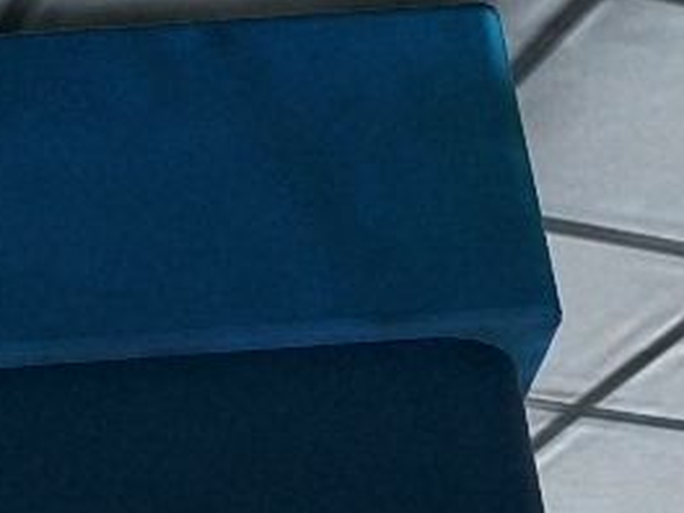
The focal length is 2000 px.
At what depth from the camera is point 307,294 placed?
0.158 meters

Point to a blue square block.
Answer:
(68, 488)

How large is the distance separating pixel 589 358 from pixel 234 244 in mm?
93

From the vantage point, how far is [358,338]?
15.8 cm

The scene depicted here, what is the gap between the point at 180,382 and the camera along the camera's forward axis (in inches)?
6.13

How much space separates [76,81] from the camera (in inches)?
6.58

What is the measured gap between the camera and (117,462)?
0.499 feet

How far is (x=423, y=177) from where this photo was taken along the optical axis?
16.4 cm

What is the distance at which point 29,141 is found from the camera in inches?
6.45

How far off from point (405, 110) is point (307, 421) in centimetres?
2.9

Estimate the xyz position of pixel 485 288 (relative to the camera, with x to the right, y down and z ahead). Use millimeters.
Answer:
(11, 2, 160)

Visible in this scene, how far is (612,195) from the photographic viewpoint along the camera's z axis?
0.693ft

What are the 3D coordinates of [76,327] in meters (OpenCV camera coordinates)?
(-0.021, 0.006, 0.155)
